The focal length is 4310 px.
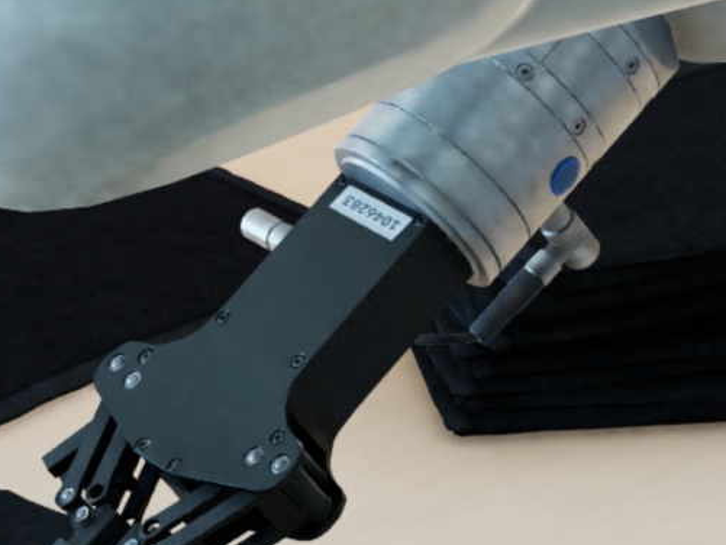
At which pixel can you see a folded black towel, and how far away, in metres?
[693,347], 1.667 metres

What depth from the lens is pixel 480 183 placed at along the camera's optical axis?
117.0cm

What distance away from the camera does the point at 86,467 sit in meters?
1.186

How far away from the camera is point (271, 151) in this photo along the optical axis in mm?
1929

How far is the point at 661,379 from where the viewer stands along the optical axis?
5.468ft

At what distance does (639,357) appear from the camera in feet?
5.463

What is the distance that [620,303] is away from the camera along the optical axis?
1.657 meters

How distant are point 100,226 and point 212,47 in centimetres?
119.4

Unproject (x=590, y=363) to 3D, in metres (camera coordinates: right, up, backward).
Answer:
(0.088, -0.035, -1.664)

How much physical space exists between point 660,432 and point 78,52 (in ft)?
3.303

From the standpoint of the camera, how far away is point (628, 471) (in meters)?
1.628

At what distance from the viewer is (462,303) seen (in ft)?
5.496

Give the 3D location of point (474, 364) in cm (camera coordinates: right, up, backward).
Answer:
(4.3, -3.6, -166.5)

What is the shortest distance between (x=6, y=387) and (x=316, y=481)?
1.887ft

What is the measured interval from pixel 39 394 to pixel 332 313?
558 millimetres
